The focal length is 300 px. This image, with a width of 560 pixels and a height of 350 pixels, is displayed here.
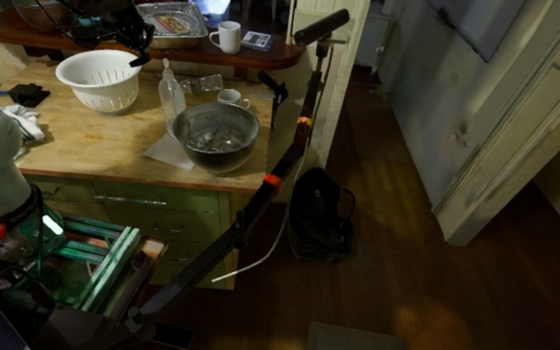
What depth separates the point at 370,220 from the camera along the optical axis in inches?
80.96

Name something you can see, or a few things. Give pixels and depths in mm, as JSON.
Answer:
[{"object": "black bag", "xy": [318, 242], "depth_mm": 1575}, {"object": "plastic water bottle", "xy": [208, 80], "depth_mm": 1259}, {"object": "white mug", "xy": [228, 40], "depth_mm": 1148}, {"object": "steel bowl", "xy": [234, 155], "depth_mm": 867}, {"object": "white plastic colander", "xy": [115, 92], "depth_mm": 1027}]

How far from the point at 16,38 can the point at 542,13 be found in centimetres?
224.8

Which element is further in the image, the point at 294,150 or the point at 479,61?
the point at 479,61

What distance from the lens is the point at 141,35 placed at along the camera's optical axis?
0.893m

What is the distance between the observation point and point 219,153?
83.0cm

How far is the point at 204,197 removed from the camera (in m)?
1.023

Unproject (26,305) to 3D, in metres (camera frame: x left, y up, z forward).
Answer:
(0.559, -0.289, 0.673)

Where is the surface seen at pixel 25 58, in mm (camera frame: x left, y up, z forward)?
(1174, 539, 1408)

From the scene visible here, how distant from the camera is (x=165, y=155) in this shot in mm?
997

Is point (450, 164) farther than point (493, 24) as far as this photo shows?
Yes

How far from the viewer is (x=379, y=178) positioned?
2350 millimetres

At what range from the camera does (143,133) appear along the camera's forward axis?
106.6 centimetres

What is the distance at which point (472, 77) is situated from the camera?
73.46 inches

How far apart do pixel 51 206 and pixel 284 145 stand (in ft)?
3.604

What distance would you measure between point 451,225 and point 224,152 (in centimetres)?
171.9

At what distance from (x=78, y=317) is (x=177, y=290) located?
0.416 m

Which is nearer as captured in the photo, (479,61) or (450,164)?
(479,61)
